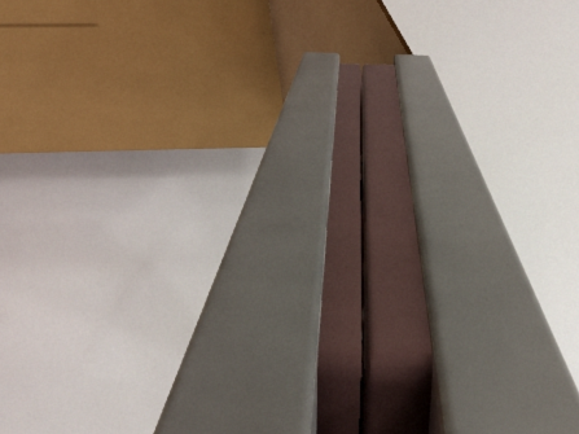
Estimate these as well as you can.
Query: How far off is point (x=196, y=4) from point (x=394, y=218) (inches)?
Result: 4.0 inches
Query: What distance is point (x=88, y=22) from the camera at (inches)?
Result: 6.2 inches
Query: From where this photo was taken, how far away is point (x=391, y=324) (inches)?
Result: 1.8 inches
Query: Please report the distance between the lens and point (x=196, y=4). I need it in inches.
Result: 6.0 inches
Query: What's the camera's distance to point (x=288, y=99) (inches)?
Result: 3.1 inches
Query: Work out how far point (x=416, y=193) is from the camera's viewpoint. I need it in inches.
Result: 2.4 inches
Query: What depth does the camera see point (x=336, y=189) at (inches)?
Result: 2.4 inches
